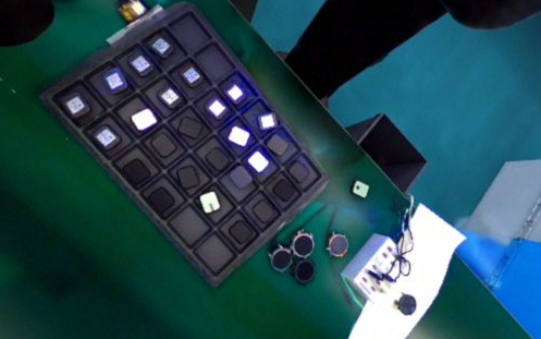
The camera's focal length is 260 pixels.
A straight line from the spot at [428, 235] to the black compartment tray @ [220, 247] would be 0.523 m long.
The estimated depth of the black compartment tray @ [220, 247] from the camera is 0.529 m.
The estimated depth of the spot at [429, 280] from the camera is 0.669 m.
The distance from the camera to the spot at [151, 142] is 0.495 m.
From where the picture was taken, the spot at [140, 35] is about 0.514 m away.
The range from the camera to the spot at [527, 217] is 1.433 m.
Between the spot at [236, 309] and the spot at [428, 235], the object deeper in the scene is the spot at [428, 235].
